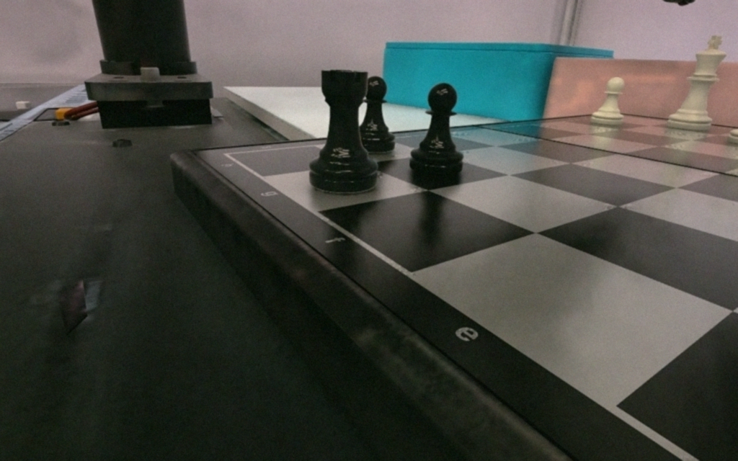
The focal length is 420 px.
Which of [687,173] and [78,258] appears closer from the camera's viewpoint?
[78,258]

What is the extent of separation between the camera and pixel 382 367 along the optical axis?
0.05 meters

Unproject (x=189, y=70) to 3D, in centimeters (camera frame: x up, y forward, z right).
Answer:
(12.2, 31.7, -13.7)

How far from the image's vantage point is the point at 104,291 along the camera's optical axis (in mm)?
85

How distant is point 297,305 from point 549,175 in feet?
0.30

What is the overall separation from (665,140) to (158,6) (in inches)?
12.56

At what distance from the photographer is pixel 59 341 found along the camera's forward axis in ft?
0.23

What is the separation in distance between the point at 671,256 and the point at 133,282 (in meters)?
0.10

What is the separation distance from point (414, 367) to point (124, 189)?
139mm

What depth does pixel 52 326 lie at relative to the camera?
7.4cm

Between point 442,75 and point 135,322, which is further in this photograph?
point 442,75

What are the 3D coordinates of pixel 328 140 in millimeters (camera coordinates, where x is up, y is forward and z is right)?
(22, 101, -10)

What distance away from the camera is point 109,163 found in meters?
0.18

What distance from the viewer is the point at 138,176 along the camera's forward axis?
16.0 centimetres

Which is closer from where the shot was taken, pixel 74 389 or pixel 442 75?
pixel 74 389

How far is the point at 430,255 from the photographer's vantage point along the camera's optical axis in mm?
71

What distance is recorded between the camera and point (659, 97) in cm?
28.2
